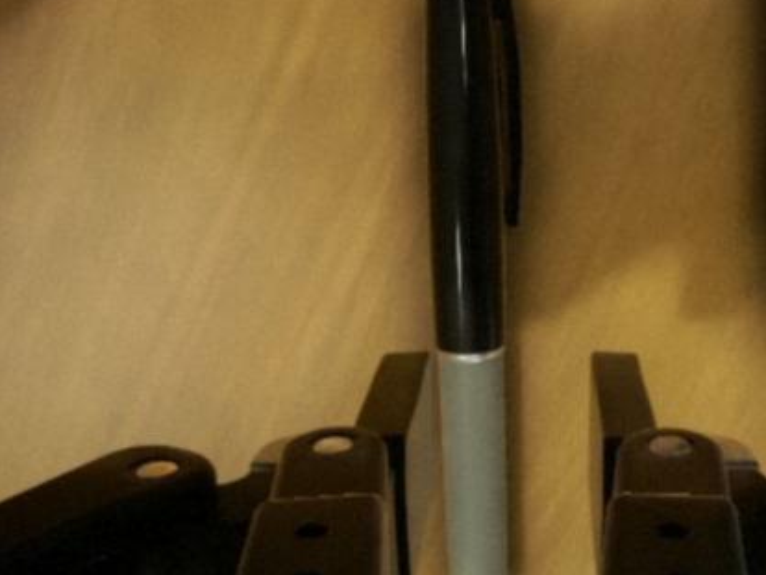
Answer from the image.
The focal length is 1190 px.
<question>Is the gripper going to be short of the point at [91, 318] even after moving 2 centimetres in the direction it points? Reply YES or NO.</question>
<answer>YES.</answer>
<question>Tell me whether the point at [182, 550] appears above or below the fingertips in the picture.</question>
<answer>In the picture, the point at [182, 550] is below the fingertips.</answer>
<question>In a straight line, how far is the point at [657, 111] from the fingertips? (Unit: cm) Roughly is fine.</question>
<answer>About 6 centimetres straight-line.</answer>
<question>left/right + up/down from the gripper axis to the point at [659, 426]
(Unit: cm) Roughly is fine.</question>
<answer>You'd move 3 centimetres right and 2 centimetres down.</answer>
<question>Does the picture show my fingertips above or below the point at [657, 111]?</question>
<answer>In the picture, the fingertips are below the point at [657, 111].</answer>
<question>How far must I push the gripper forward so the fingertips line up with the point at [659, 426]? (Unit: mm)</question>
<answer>Close to 44 millimetres.</answer>
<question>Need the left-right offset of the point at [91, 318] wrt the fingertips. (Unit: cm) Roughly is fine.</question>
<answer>Around 8 centimetres left.</answer>
